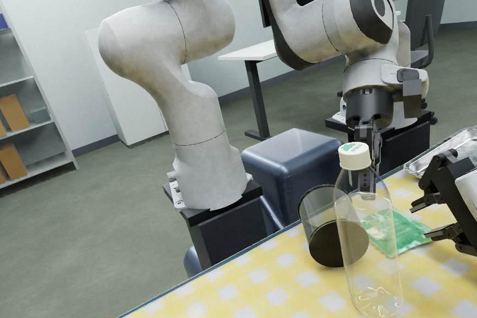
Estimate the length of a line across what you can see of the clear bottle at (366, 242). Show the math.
Actual size ≈ 5.8 cm
Endpoints: (341, 246), (396, 239)
Size in pixels = √((396 - 341)² + (246 - 239)²) = 55 px
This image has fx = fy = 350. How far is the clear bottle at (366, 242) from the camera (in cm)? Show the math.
Distance = focal length × actual size / size in pixels = 350 × 5.8 / 55 = 36.9 cm
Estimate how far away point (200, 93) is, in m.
0.64
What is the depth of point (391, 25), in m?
0.55
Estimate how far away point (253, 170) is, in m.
0.89
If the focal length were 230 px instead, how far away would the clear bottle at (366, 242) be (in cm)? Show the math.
Distance = focal length × actual size / size in pixels = 230 × 5.8 / 55 = 24.3 cm
